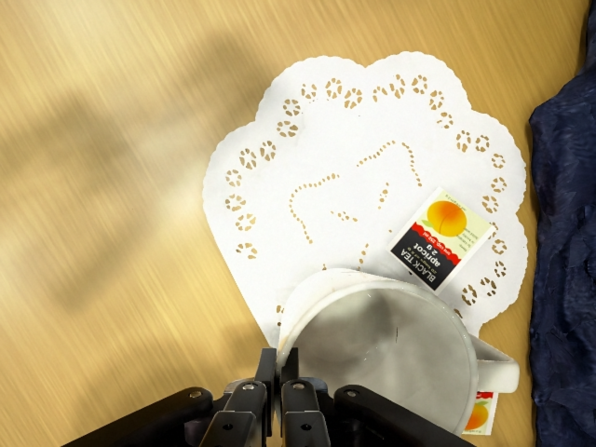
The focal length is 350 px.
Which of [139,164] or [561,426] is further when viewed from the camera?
[561,426]

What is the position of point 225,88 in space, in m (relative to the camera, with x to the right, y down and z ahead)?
(-0.050, -0.093, 0.242)

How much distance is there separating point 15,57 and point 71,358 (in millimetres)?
202

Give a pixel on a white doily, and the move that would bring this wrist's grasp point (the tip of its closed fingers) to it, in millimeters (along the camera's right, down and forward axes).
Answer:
(277, 266), offset (-6, -41, 77)

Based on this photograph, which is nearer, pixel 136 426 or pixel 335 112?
pixel 136 426

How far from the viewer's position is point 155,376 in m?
0.247

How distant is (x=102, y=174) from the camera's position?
23.6 cm

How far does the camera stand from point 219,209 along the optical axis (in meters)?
0.243

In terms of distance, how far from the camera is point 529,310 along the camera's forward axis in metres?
0.275

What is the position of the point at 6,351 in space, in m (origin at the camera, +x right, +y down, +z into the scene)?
(-0.196, 0.086, 0.236)

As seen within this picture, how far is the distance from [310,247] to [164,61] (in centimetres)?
16.1

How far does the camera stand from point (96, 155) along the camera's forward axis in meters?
0.235

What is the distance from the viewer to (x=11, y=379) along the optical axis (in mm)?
237

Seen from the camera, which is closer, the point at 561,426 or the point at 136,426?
the point at 136,426

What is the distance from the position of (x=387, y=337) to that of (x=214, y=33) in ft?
0.778

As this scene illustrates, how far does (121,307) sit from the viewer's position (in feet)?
0.794

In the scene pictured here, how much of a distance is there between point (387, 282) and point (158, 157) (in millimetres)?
174

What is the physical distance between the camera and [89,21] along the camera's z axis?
231 millimetres

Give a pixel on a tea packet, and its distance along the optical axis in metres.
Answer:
[444,222], 0.259 metres
